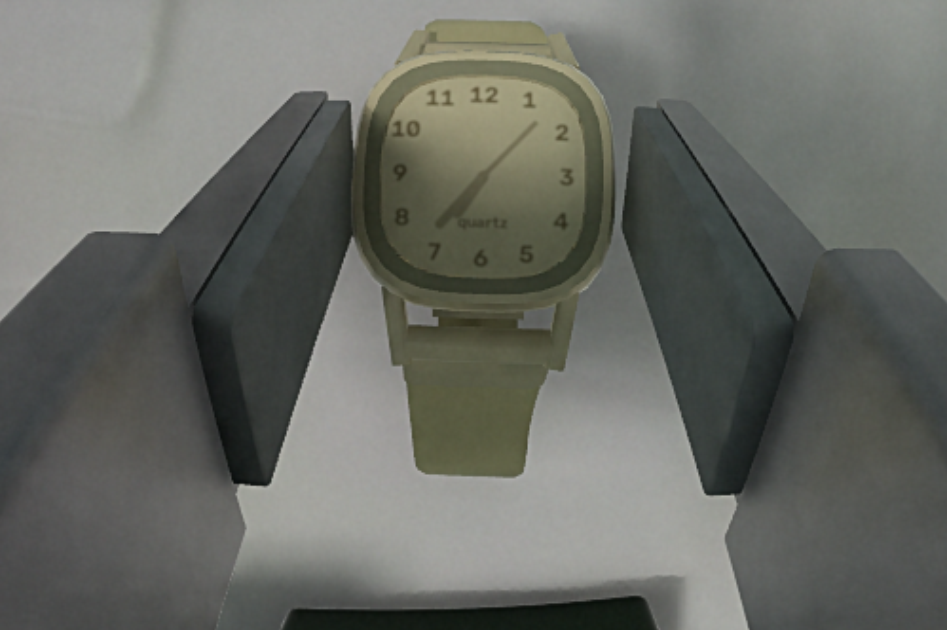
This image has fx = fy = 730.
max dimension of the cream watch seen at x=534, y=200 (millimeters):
68
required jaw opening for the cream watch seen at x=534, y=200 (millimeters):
31
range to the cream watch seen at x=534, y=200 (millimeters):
91
